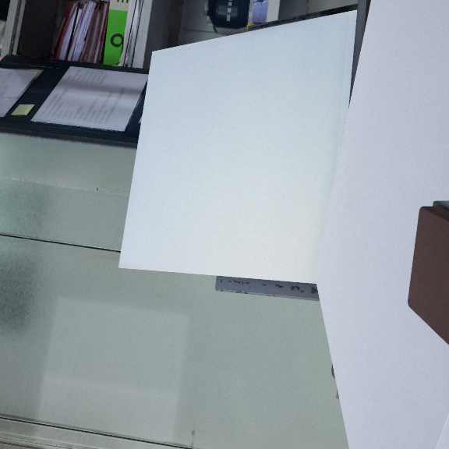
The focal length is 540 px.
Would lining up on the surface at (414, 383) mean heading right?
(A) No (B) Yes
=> (B) Yes
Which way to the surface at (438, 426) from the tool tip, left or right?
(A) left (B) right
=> (B) right
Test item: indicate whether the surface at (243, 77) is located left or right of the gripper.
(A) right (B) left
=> (A) right
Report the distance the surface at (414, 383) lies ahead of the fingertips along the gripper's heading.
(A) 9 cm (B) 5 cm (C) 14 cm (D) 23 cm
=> (B) 5 cm
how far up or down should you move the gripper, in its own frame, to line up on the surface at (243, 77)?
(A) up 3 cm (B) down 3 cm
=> (A) up 3 cm
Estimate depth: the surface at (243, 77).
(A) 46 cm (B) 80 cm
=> (A) 46 cm
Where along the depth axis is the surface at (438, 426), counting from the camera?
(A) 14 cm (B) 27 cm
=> (A) 14 cm
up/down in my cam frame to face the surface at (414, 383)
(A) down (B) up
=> (A) down
